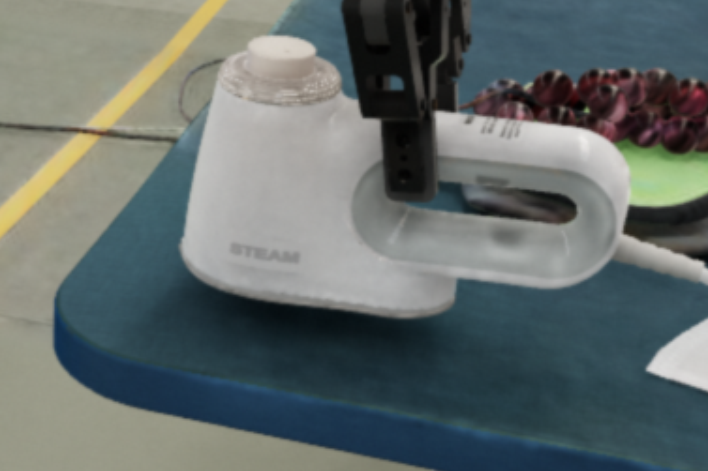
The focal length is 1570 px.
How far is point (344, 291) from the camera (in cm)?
70.4
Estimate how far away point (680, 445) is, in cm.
65.8
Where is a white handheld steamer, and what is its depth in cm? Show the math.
Position in the image: (325, 222)
Edges: (199, 149), (700, 274)
Size in pixels = sqrt((700 - 199)^2 + (274 - 149)^2) = 516 px
Physical size ≈ 22.2 cm
Distance = focal length * physical size / size in pixels = 1570 * 22.2 / 516 = 67.5 cm
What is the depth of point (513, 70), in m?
1.044
